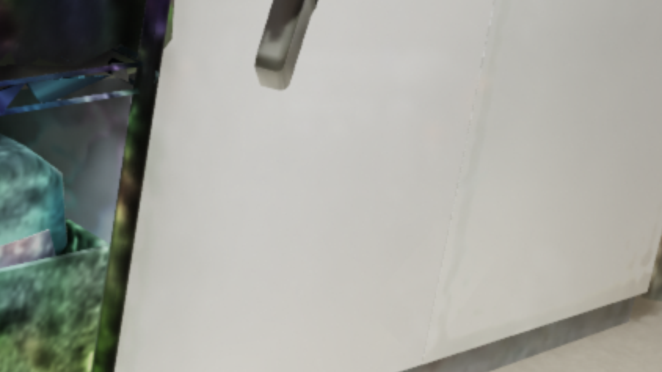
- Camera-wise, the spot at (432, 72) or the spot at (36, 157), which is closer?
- the spot at (36, 157)
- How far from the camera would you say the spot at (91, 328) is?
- about 2.03m
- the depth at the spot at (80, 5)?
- about 1.82m
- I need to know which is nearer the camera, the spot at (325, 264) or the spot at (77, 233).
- the spot at (77, 233)
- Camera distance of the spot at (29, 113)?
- about 2.14m
